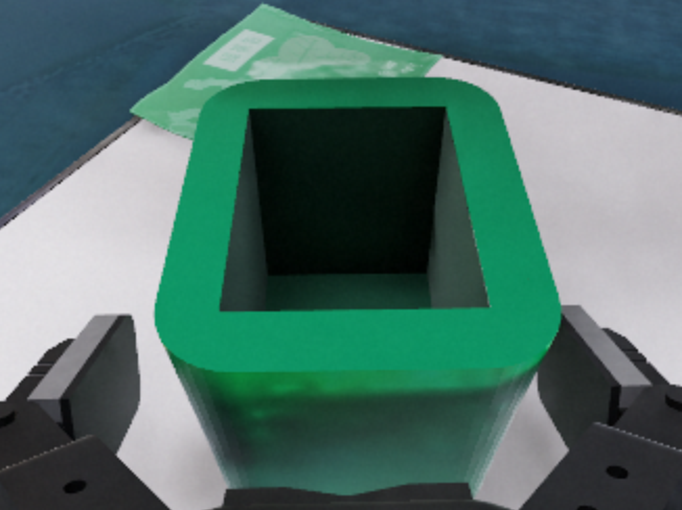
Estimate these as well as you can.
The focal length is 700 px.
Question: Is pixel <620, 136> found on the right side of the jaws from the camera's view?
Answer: Yes.

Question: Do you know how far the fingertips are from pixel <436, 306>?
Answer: approx 35 millimetres

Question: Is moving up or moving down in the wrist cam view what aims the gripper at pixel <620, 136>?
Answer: Shift up.

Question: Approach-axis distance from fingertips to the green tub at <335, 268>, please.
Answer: It's 42 millimetres.

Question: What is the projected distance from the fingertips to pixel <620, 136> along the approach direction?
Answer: I'd say 110 millimetres.

